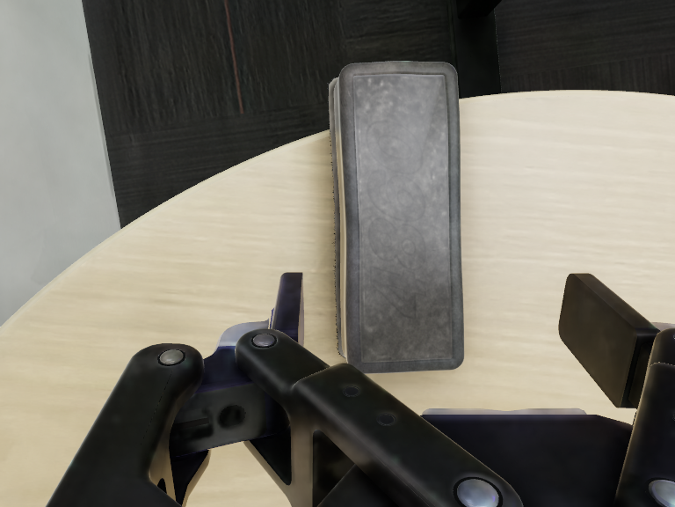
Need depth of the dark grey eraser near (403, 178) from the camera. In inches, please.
~8.2 in
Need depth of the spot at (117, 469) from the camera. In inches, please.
~3.0 in
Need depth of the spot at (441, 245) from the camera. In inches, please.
~8.3 in
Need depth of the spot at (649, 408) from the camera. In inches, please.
~3.3 in
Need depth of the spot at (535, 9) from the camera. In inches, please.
~35.7 in
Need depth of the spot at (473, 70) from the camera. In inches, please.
~33.2 in
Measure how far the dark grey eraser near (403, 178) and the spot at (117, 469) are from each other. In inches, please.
~6.1 in
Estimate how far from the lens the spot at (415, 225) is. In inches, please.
~8.2 in
